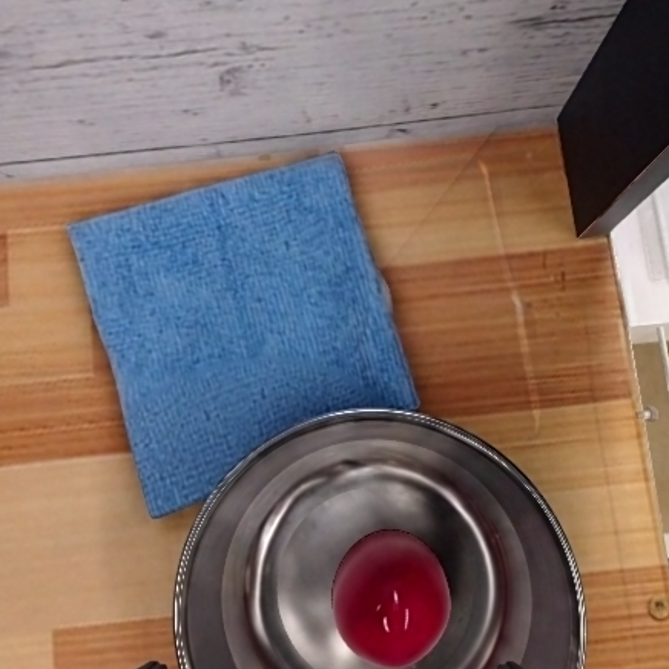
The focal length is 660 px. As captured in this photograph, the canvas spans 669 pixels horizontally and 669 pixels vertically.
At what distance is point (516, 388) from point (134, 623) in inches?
6.27

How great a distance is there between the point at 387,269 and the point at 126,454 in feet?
0.386

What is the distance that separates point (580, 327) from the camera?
0.242 metres

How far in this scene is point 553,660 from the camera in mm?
187

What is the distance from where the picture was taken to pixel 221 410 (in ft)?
0.757

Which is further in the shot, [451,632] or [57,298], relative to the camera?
[57,298]

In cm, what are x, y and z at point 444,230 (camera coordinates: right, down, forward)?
(4.2, -3.9, 25.1)

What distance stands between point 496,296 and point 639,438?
0.238 ft

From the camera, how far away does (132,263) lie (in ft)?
0.797

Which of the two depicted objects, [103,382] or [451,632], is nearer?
[451,632]

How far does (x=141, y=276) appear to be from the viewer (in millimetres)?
242

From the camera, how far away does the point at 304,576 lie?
22.4 cm

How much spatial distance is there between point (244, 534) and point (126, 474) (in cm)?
5.0

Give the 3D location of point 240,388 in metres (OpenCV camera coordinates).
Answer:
(-0.033, 0.019, 0.232)

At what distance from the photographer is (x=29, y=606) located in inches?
8.94

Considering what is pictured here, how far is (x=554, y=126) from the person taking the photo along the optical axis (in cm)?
25.9

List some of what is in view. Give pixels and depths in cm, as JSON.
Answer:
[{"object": "blue cloth", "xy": [203, 283], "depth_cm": 24.0}, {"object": "red rounded toy", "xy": [398, 566], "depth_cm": 19.0}]
